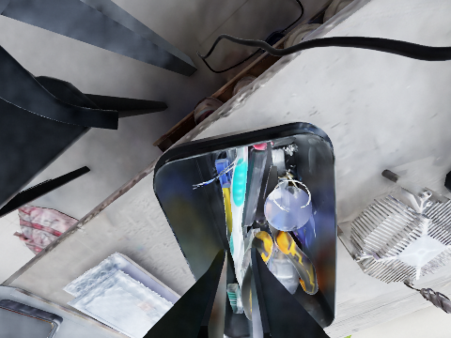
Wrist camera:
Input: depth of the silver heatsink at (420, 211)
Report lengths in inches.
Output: Approx. 5.4 inches
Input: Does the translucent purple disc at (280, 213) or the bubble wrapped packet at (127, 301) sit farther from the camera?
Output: The bubble wrapped packet
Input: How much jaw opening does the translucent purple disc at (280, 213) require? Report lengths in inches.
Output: Approx. 1.5 inches
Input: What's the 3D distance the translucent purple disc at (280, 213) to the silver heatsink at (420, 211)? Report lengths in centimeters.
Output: Approx. 10.6 centimeters
